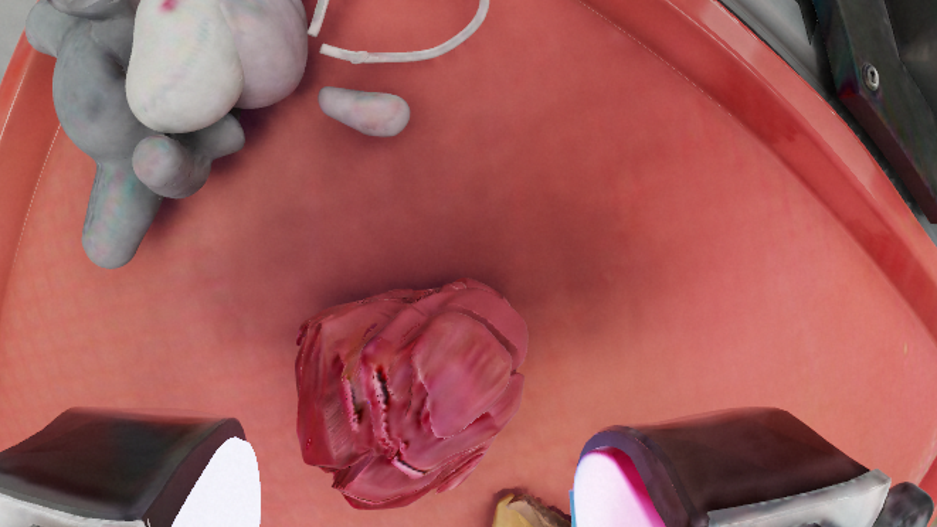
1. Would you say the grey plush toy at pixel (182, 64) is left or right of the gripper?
left
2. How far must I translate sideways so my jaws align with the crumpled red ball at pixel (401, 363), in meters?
0.003m left
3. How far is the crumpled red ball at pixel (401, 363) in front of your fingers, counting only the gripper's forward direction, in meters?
0.016m
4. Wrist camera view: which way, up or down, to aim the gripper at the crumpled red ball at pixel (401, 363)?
up
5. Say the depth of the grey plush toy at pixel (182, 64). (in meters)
0.070m
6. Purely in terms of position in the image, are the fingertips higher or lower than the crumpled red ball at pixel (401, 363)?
lower
